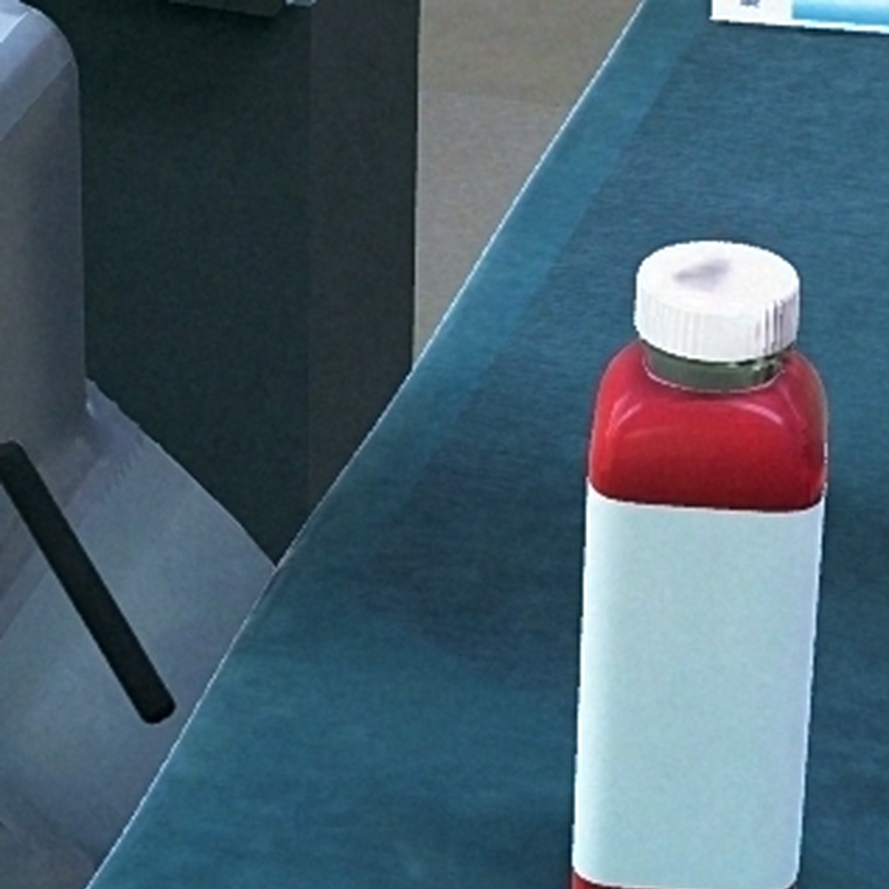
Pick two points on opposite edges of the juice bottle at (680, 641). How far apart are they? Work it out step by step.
Actual size ≈ 5.7 cm
Endpoints: (583, 636), (813, 648)
Apparent size = √((813 − 583)² + (648 − 636)²) = 230 px
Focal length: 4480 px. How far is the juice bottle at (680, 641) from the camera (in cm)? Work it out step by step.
Depth = focal length × actual size / apparent size = 4480 × 5.7 / 230 = 111.0 cm
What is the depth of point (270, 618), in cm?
129.3
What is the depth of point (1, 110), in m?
1.552
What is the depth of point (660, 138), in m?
1.613
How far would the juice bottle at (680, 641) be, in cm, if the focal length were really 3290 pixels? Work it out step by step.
Depth = focal length × actual size / apparent size = 3290 × 5.7 / 230 = 81.5 cm
